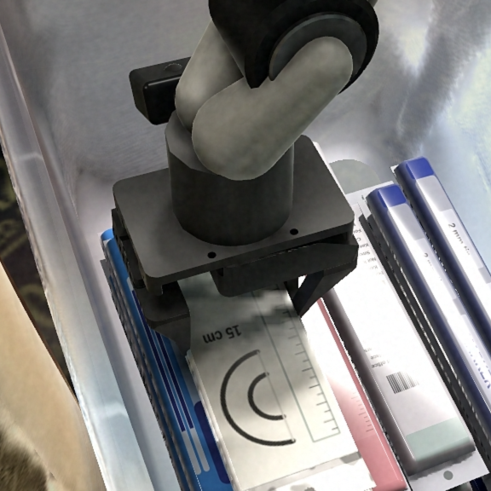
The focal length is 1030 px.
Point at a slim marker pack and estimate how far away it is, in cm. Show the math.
Position in the image: (488, 403)
Opposite edges: (443, 353), (478, 334)
Size in the image = sqrt((478 - 443)^2 + (353 - 334)^2) = 40 px
True size ≈ 2.3 cm
Depth = focal length * true size / size in the image = 1030 * 2.3 / 40 = 59.2 cm
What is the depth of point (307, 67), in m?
0.393
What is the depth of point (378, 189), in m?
0.630
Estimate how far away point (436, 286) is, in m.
0.595
